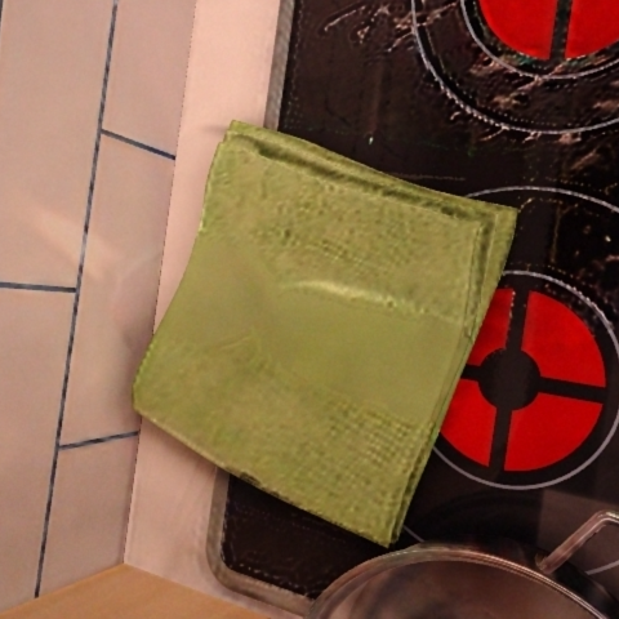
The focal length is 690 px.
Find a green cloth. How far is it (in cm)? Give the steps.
Position in the image: (277, 317)
Endpoints: (259, 488), (374, 169)
Span in pixels = √((374 − 259)² + (488 − 169)²) = 339 px
Actual span ≈ 10.3 cm
Distance from the camera = focal length × actual span / span in pixels = 690 × 10.3 / 339 = 21.0 cm
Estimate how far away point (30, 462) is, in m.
0.203
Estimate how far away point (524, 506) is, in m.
0.186
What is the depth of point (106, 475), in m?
0.232
